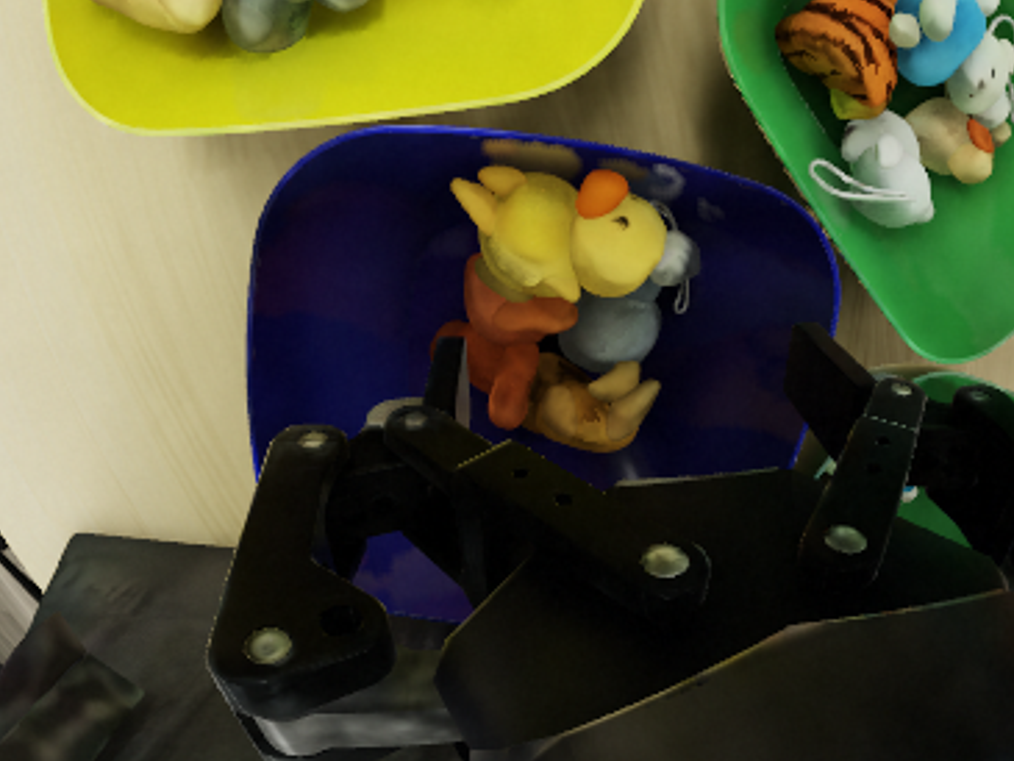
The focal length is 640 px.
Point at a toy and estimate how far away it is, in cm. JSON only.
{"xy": [957, 54], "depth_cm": 19.9}
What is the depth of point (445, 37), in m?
0.213
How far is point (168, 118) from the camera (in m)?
0.175
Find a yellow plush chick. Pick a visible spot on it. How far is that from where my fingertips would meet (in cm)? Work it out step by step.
Where the fingertips would meet: pixel (626, 343), depth ≈ 17.5 cm
Yellow plush chick: pixel (529, 220), depth ≈ 21.1 cm
Forward = object depth − fingertip depth = 21.1 − 17.5 = 3.6 cm
Right of the fingertips ≈ -2.8 cm
Down from the fingertips ≈ -3.8 cm
Distance = √(forward² + right² + down²) = √(3.6² + (-2.8)² + (-3.8)²) = 5.9 cm
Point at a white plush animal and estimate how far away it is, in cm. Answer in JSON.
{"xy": [876, 151], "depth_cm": 22.2}
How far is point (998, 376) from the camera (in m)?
0.320
